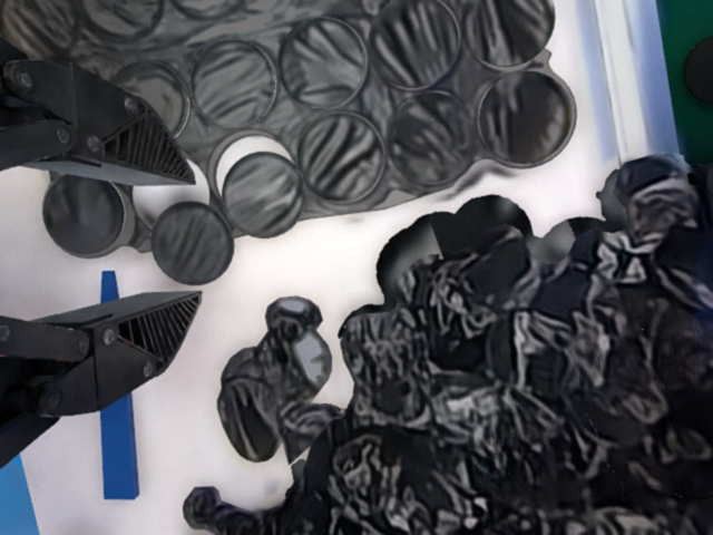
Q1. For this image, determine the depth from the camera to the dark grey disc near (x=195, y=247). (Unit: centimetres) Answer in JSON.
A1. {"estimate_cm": 20.2}

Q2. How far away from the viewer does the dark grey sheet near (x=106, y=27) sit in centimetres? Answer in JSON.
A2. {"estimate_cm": 19.9}

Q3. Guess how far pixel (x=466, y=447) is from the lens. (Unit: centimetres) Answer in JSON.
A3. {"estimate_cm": 19.2}

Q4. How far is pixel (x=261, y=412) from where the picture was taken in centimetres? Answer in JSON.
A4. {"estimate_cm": 20.4}

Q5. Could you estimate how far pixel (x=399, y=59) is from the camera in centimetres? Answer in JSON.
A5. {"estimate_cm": 19.1}

